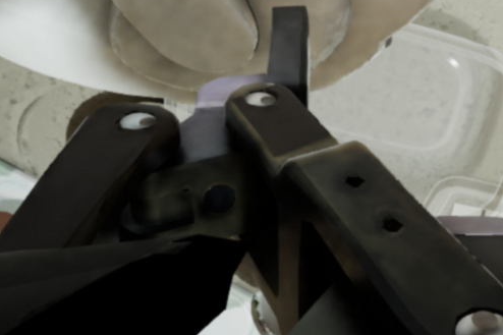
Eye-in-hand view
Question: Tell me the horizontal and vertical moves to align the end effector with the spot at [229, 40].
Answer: Left: 5.2 centimetres, down: 2.9 centimetres

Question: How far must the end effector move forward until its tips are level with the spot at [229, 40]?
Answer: ~6.1 centimetres

